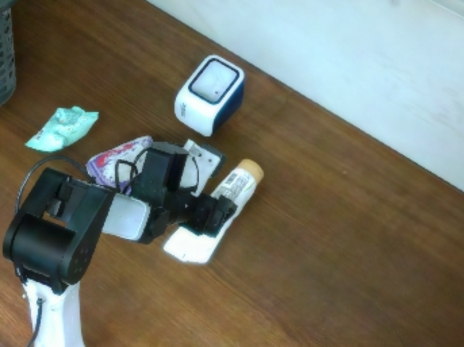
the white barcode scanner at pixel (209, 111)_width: 0.14 metres
